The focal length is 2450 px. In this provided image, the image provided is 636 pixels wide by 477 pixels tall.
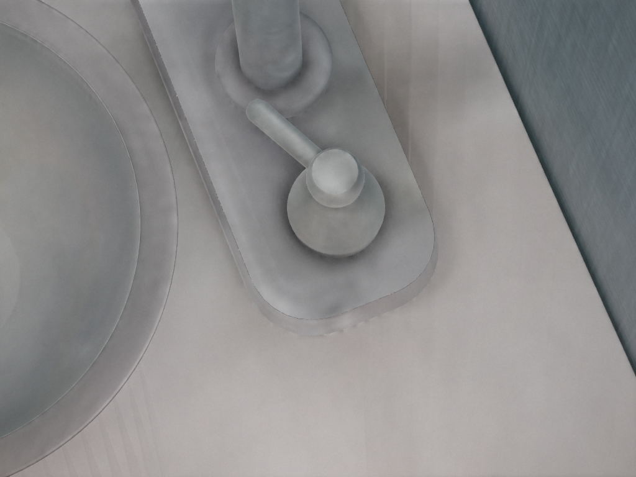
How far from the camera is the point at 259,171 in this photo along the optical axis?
2.353 feet

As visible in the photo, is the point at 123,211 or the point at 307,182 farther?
the point at 123,211

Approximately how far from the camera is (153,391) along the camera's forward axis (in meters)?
0.716

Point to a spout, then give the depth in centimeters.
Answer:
[281, 38], 67.7 centimeters

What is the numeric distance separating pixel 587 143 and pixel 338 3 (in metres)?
0.105

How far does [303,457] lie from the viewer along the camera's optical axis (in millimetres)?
711

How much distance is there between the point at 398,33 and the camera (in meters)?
0.742

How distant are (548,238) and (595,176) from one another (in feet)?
0.196

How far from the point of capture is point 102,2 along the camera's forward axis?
74.5 centimetres

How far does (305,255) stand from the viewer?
71.1 cm

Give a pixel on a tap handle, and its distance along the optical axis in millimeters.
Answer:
(340, 197), 669 millimeters

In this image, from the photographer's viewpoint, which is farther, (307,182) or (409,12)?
(409,12)

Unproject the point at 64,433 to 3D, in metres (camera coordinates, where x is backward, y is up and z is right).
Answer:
(-0.712, -0.057, -0.073)

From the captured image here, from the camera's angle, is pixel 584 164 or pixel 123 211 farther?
pixel 123 211

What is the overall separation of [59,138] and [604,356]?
0.614ft

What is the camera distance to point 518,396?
714 mm

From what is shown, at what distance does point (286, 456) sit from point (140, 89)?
0.393 feet

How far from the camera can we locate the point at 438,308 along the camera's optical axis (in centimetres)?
72.1

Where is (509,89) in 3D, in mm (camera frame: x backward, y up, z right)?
(-744, 45, 58)
